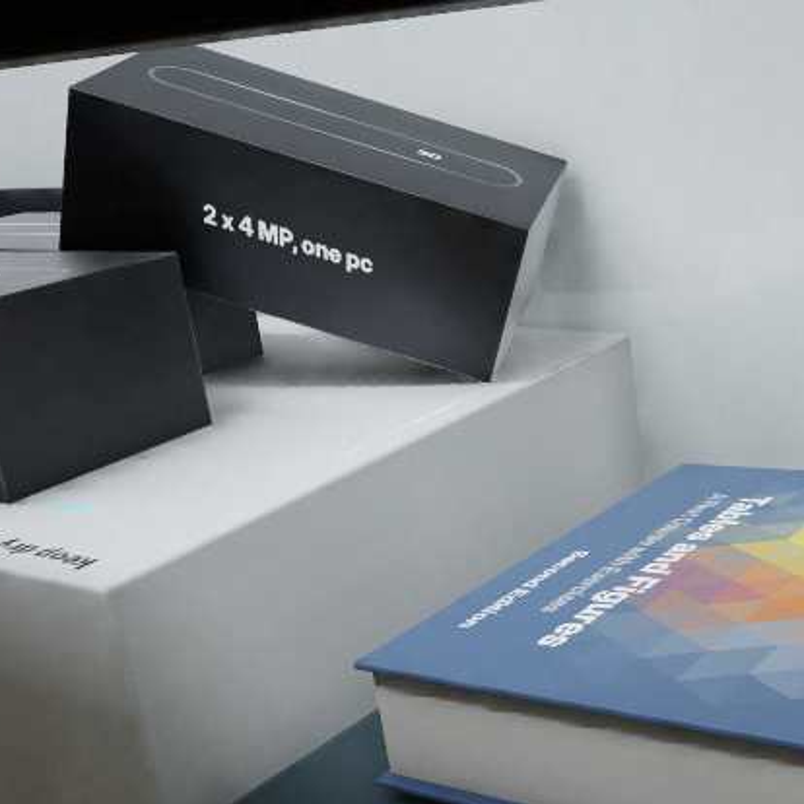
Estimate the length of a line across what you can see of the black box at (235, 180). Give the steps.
Real size ≈ 20.8 cm
Edges: (66, 128), (537, 274)
Size in the image = √((537 - 66)² + (274 - 128)²) = 493 px
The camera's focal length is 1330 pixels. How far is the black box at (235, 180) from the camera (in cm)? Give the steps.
Depth = focal length · real size / size in the image = 1330 · 20.8 / 493 = 56.1 cm
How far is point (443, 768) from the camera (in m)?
0.395
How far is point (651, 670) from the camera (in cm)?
36.6
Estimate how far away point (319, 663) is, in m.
0.490
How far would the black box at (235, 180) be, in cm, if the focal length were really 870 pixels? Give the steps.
Depth = focal length · real size / size in the image = 870 · 20.8 / 493 = 36.7 cm
